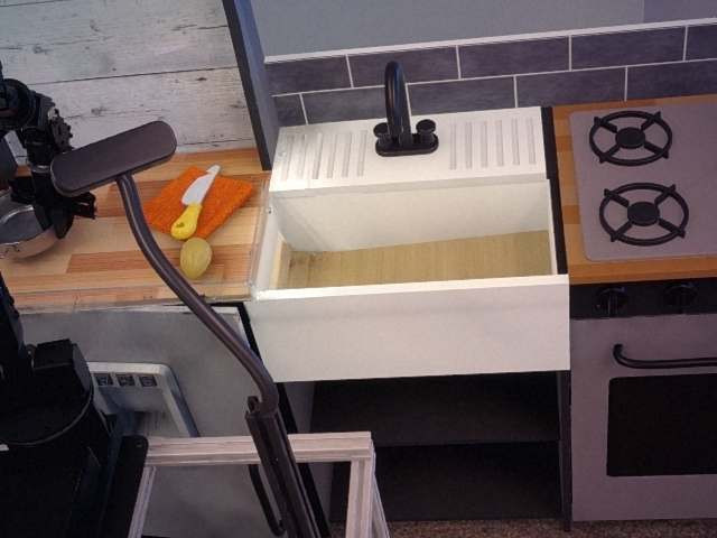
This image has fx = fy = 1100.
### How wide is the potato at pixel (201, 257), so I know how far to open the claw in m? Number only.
0.03

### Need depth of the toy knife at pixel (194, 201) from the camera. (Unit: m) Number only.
1.26

